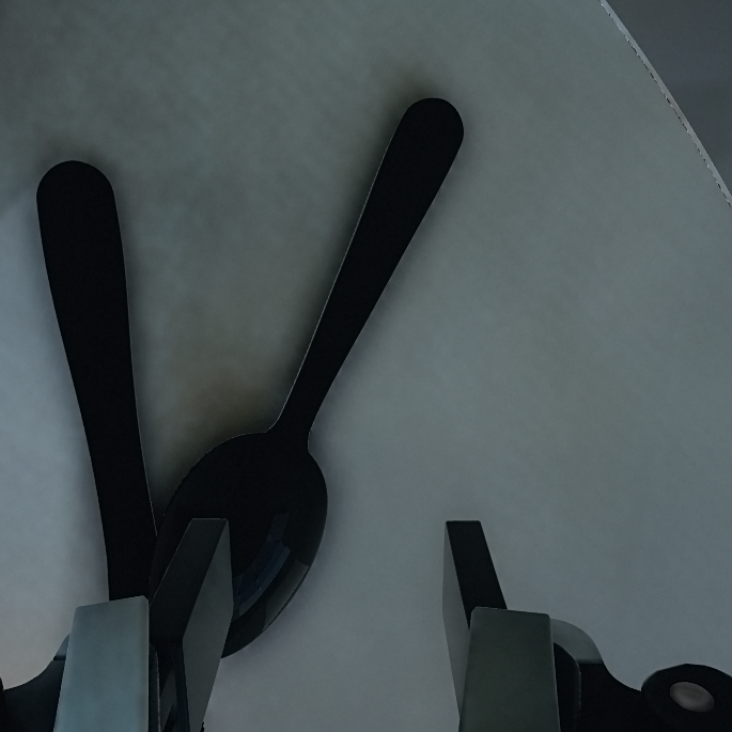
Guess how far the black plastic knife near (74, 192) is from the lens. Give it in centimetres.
18.6 centimeters
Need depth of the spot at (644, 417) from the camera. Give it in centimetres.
20.0 centimeters
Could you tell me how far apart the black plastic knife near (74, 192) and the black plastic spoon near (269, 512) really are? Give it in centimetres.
9.7 centimeters
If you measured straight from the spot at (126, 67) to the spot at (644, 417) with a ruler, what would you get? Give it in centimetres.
17.2 centimeters
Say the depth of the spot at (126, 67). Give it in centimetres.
19.7 centimeters
